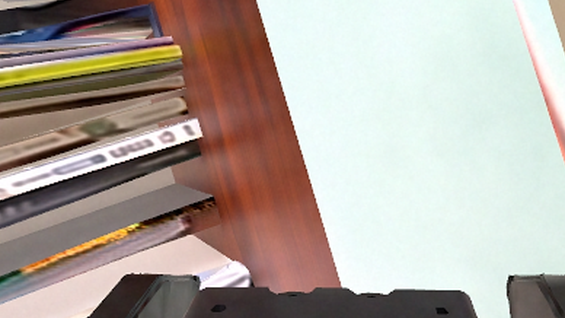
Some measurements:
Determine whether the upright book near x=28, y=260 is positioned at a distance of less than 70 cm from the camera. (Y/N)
Y
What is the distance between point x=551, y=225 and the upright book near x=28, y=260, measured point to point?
46.6 cm
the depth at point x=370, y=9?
22.6 cm
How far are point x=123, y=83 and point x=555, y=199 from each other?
42.5 cm
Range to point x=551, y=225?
17.6 cm
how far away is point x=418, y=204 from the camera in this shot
23.9 cm
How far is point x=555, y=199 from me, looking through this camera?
17.1 cm
